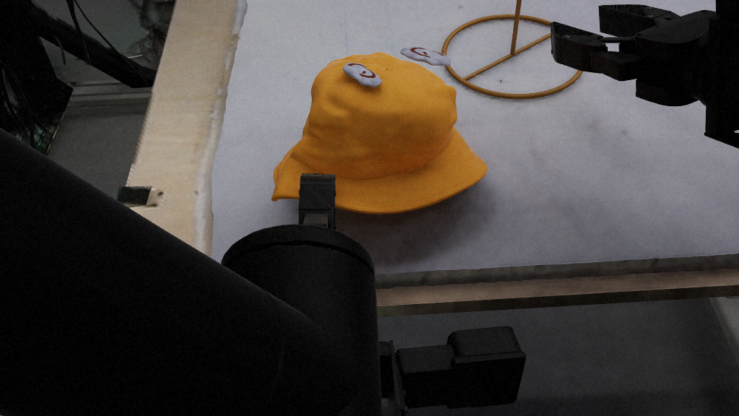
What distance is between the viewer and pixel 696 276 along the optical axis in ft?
2.173

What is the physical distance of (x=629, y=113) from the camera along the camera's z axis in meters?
0.784

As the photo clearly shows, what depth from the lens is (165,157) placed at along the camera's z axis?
80.0cm

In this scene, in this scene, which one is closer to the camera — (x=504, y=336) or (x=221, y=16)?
(x=504, y=336)

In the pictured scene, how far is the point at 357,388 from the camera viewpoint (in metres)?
0.305

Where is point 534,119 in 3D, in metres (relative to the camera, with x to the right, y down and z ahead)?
(0.171, -0.092, 0.784)

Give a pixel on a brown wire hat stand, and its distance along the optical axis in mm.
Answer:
(462, 80), 826 mm

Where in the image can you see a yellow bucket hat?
(374, 146)

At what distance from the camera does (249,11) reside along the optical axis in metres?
0.957

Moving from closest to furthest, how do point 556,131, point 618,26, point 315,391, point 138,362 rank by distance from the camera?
1. point 138,362
2. point 315,391
3. point 618,26
4. point 556,131

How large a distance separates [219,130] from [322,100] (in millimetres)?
257

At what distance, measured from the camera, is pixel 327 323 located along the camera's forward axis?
0.313m

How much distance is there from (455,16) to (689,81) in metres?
0.395

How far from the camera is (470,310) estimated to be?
2.185ft

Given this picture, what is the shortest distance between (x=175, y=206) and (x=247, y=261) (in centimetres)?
44.1

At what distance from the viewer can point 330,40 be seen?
0.900 meters

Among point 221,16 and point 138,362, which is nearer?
point 138,362

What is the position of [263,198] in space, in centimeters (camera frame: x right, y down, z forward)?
(-10.1, -0.9, 72.3)

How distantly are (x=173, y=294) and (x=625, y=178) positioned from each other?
57.4 centimetres
